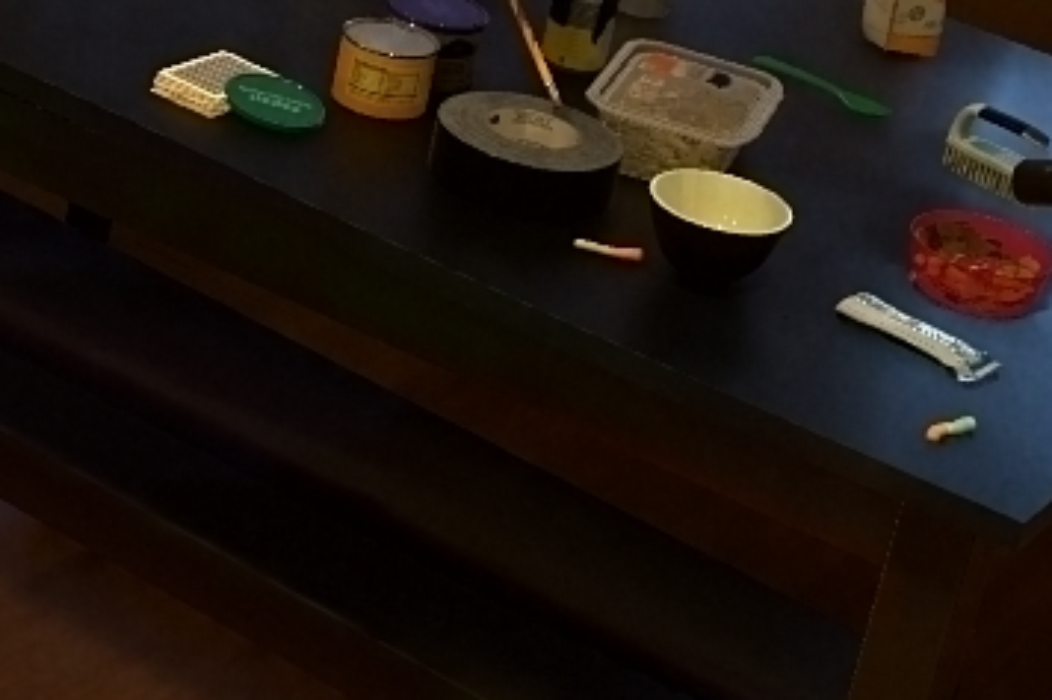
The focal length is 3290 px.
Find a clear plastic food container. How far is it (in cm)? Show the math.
Pixel: (675, 131)
Edge pixels: (586, 91), (752, 140)
Size in the image = √((752 − 586)² + (140 − 91)²) = 173 px
Actual size ≈ 14.4 cm
Distance from the camera = focal length × actual size / size in the image = 3290 × 14.4 / 173 = 273.8 cm
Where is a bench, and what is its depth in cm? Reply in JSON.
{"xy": [391, 583], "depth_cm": 264.8}
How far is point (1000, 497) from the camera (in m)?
2.35
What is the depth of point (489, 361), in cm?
255.9
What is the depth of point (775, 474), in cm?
244.0
